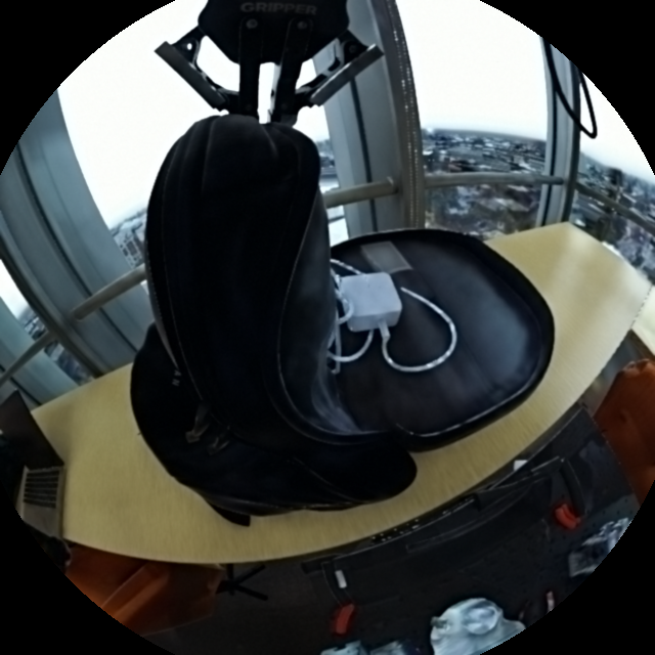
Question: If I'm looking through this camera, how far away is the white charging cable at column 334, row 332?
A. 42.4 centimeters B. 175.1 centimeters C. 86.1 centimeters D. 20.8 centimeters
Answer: D

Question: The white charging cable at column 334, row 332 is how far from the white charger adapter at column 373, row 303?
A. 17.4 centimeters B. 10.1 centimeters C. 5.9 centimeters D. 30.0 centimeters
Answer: C

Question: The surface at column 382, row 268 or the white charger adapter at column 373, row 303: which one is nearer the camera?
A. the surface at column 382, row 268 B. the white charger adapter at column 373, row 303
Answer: B

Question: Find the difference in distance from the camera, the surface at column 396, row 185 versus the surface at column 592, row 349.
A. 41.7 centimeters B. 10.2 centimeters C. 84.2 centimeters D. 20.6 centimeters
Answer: D

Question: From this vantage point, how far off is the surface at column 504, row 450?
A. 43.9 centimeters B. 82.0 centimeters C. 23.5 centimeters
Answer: C

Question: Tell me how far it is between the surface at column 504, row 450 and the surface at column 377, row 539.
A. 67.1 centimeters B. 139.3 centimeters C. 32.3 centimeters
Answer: A

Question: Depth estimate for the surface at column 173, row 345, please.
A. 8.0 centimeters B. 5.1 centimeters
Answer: A

